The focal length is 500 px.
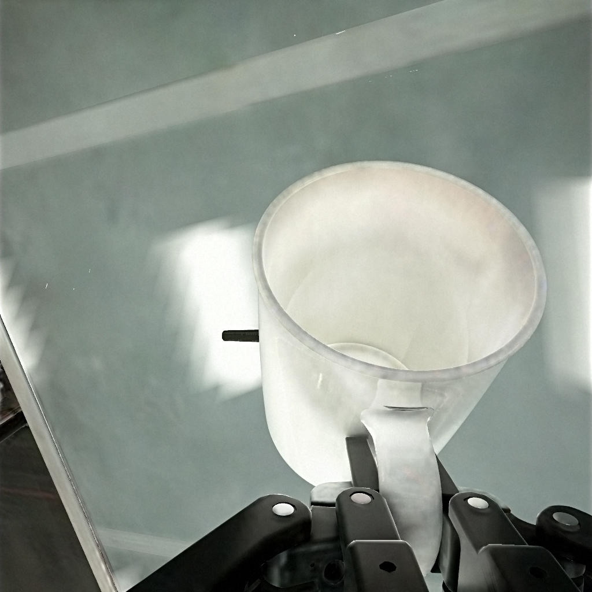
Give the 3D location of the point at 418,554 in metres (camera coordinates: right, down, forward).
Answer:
(0.030, 0.063, 0.121)

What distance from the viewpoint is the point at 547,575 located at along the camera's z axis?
8.7 cm

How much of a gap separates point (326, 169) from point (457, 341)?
91 mm

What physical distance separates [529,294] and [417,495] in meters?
0.069

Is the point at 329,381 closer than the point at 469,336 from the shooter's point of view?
Yes

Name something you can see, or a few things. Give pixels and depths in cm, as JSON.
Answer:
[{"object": "dark pen", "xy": [247, 337], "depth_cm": 35.1}, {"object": "white mug", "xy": [432, 329], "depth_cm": 22.3}]

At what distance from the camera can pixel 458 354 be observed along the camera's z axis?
0.207 metres

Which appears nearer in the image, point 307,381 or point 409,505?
point 409,505

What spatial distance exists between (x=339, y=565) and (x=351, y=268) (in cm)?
12.8

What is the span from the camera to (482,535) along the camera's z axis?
0.104 m

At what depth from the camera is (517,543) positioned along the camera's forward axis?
0.102 m

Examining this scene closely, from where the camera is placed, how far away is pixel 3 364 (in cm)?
47.9

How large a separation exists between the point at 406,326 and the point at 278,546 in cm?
15.0

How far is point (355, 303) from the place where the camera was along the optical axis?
23.7 cm

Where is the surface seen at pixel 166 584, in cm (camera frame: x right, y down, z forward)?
(-2.3, 5.0, 8.6)

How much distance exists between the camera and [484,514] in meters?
0.113

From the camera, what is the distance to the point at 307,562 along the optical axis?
108 millimetres

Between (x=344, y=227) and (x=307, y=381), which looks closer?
(x=307, y=381)
